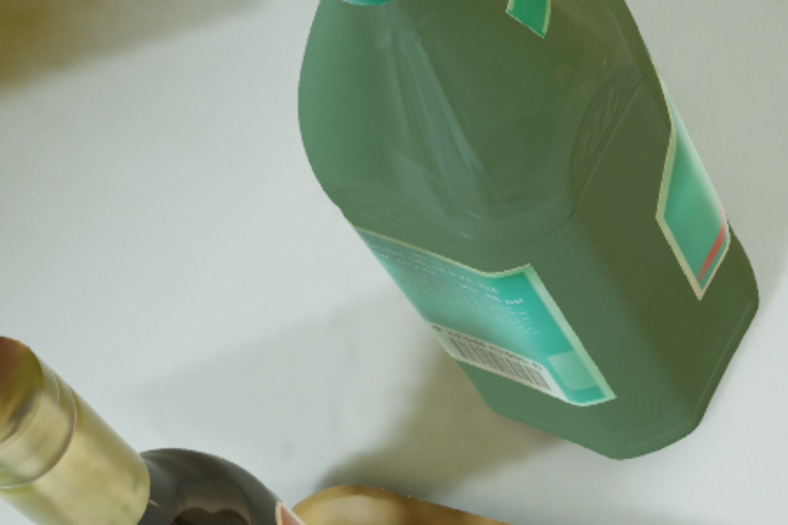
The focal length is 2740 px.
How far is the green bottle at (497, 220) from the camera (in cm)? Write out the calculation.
Actual size ~ 8.4 cm
Edge pixels: (388, 273), (686, 131)
Apparent size = sqrt((686 - 388)**2 + (273 - 131)**2) = 330 px
Depth = focal length * actual size / apparent size = 2740 * 8.4 / 330 = 69.7 cm
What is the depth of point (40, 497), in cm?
59.4
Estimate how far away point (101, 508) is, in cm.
60.8
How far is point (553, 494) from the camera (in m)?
0.79
